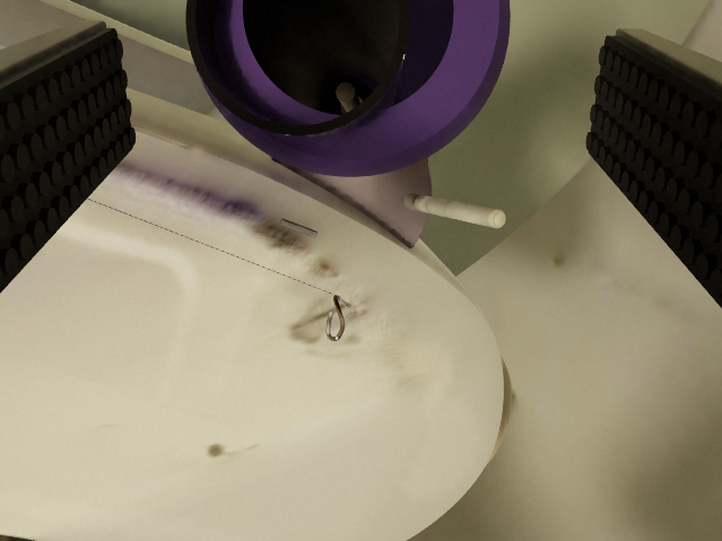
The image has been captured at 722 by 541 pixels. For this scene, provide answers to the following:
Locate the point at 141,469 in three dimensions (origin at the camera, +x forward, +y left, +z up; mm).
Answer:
(219, 66, -60)

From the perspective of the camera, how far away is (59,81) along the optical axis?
94 mm

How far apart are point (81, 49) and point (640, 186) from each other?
8.2 cm

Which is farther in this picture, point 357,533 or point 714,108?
point 357,533

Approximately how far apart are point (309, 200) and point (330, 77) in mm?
42

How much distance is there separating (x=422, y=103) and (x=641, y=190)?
0.127ft

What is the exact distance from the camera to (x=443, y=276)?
9.94 inches

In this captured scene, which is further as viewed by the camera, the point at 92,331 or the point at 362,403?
the point at 362,403

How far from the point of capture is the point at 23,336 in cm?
19.8

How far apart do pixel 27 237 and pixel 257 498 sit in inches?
6.64

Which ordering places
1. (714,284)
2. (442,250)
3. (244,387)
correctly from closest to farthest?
(714,284)
(244,387)
(442,250)

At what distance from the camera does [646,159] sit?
98mm

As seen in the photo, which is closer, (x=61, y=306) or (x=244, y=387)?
(x=61, y=306)

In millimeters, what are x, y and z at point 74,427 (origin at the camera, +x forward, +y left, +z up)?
(209, 83, -45)

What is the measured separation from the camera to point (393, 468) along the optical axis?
0.818 feet

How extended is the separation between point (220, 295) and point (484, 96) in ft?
0.38

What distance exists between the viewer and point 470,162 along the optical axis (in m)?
0.53

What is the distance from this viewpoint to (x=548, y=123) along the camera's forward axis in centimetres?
53.2

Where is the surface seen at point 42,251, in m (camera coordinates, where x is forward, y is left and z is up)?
(0.196, 0.086, 0.005)

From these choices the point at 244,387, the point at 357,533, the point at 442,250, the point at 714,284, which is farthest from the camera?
the point at 442,250

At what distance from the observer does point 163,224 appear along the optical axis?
0.673 feet

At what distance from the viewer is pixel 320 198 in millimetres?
233

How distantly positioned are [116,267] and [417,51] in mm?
102
